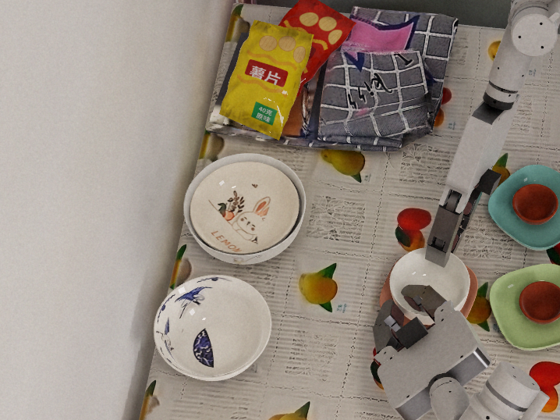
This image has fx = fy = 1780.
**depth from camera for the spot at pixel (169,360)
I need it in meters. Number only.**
2.75

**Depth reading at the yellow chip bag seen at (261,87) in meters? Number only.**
3.00

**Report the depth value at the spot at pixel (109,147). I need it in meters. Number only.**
2.55

